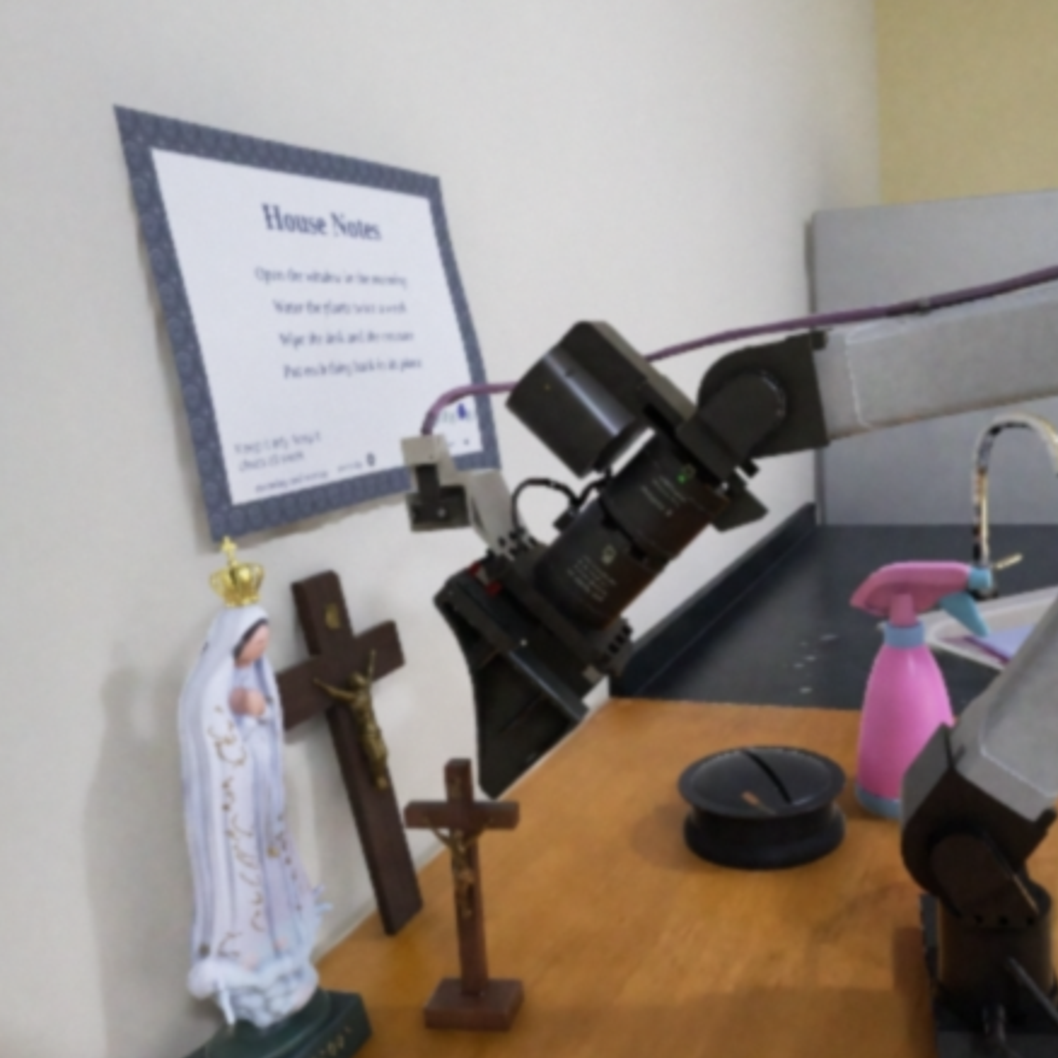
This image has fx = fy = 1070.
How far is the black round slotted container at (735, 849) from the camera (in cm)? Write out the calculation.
Physical size ≈ 12.7 cm
Edges: (684, 839), (845, 836)
Size in pixels = sqrt((845 - 684)^2 + (839 - 836)^2) = 161 px
Depth = focal length * physical size / size in pixels = 1070 * 12.7 / 161 = 84.4 cm
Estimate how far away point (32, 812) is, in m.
0.545
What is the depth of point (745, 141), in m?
1.786
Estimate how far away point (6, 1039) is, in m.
0.531
